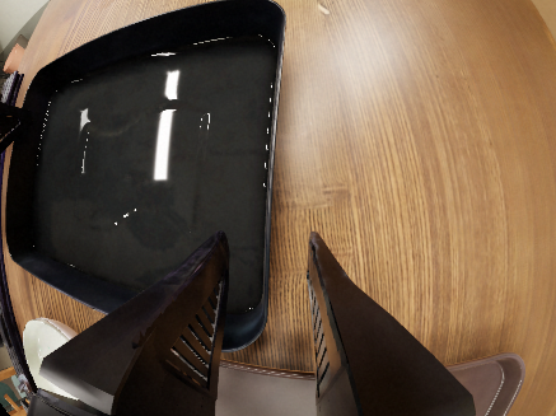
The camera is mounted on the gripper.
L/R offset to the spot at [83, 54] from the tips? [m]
Probably 0.163 m left.

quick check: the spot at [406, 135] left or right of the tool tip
Right for the spot at [406, 135].

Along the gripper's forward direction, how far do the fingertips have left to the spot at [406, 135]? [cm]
6.4 cm ahead.

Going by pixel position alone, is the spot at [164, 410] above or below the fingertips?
The spot at [164, 410] appears below the fingertips in the photo.

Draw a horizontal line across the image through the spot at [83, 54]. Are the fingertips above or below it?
In the image, the fingertips are below the spot at [83, 54].

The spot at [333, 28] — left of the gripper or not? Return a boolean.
False

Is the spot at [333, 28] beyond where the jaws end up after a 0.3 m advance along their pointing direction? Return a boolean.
False

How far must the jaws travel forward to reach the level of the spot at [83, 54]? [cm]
Estimated 10.5 cm.

